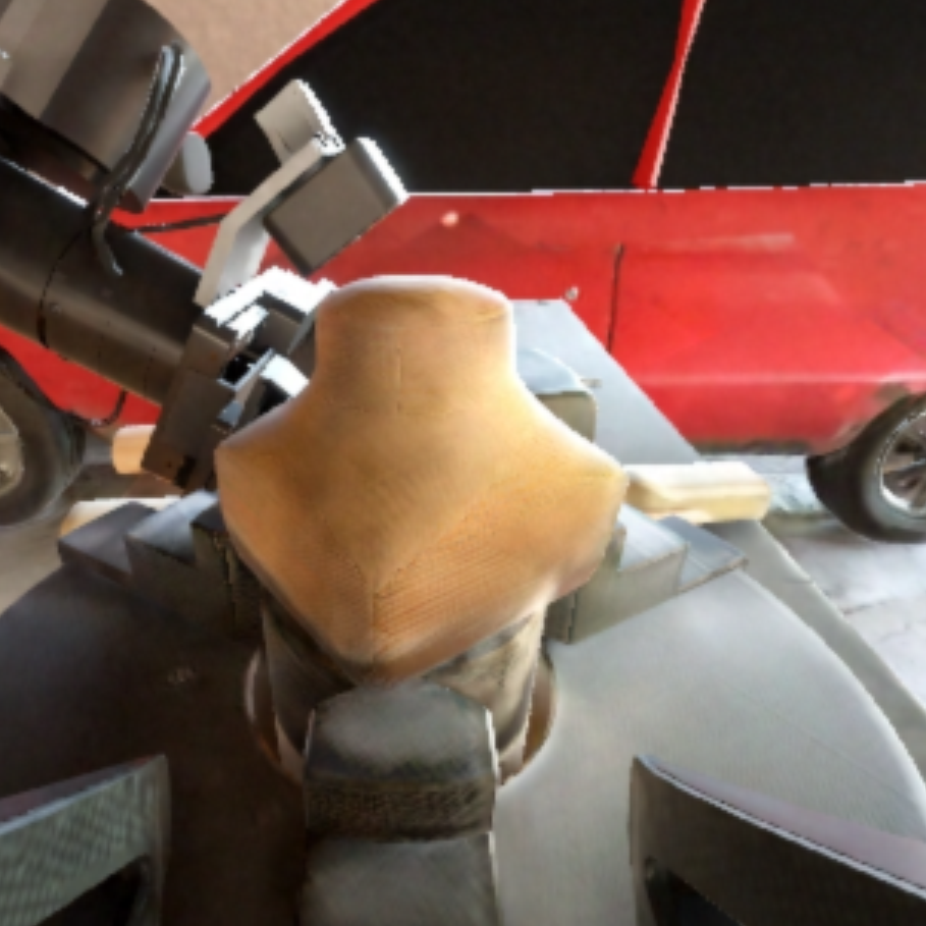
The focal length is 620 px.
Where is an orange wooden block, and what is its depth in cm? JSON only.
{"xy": [423, 414], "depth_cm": 8.3}
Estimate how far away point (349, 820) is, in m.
0.075
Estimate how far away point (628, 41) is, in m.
1.267
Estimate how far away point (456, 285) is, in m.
0.087
